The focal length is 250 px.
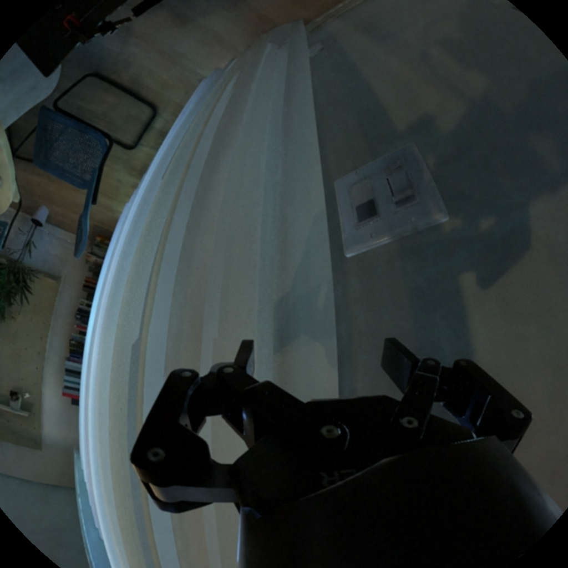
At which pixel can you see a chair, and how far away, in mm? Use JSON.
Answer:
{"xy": [90, 131], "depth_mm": 718}

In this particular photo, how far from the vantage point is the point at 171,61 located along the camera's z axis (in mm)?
819

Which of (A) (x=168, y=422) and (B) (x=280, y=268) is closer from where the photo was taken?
(A) (x=168, y=422)

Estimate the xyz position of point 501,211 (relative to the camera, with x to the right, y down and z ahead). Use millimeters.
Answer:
(191, -64, 154)

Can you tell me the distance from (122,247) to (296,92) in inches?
13.77

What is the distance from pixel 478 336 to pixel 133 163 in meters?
2.004

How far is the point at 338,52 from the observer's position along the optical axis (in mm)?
441

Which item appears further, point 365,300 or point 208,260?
point 365,300

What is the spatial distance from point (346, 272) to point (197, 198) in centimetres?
18.3

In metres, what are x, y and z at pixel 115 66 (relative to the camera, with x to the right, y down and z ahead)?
(-0.911, -1.171, 0.748)

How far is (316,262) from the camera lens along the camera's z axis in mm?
146

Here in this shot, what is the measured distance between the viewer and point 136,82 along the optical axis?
88.4cm

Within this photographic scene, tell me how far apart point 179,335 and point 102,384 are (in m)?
0.193

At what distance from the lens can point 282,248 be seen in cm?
17.3

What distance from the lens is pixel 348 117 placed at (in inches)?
13.15

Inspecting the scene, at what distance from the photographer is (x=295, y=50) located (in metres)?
0.372

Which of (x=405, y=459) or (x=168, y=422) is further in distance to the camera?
(x=168, y=422)

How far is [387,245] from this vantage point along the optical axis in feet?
0.768
